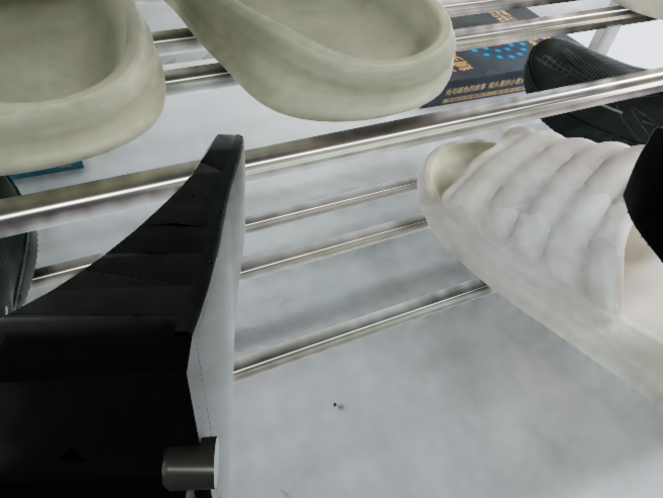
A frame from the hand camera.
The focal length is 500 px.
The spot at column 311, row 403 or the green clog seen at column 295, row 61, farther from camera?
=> the spot at column 311, row 403
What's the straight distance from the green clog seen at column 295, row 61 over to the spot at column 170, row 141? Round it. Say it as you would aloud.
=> fourteen inches
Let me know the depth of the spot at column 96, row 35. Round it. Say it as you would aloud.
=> seven inches
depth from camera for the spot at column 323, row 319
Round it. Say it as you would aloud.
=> fifteen inches
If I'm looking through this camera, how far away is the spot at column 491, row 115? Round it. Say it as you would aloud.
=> eight inches
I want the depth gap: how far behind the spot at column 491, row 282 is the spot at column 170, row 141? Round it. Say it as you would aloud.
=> eight inches
